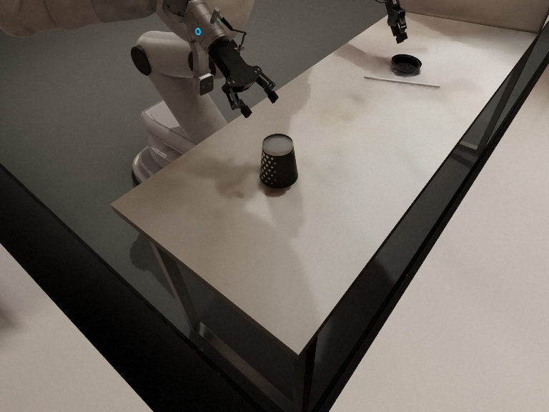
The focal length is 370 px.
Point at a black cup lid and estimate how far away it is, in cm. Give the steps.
Position in the image: (409, 60)
Edges: (392, 64), (421, 64)
Span in the image = 421 − 392 = 29 px
True span ≈ 9.0 cm
Distance from the camera = focal length × true span ÷ span in the image = 370 × 9.0 ÷ 29 = 114.8 cm
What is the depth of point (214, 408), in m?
1.101
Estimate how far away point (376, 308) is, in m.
1.302
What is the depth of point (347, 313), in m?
1.293
